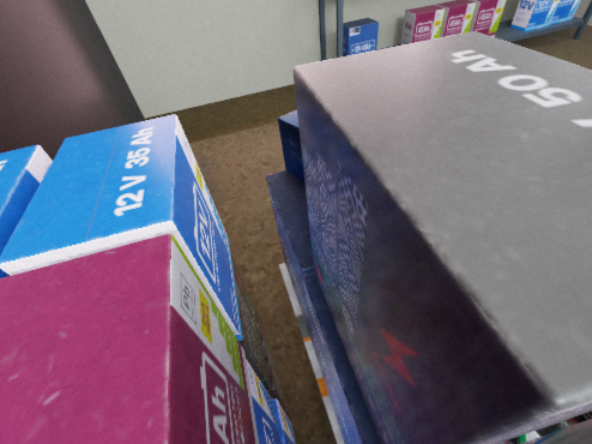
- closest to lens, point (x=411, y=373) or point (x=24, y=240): Point (x=411, y=373)
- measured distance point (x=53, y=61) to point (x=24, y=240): 124.2 cm
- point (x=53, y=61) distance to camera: 111.0 cm
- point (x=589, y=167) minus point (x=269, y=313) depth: -85.3 cm
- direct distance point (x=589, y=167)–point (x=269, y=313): 92.9 cm
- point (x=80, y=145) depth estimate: 34.6 cm
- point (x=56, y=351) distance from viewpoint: 17.0 cm
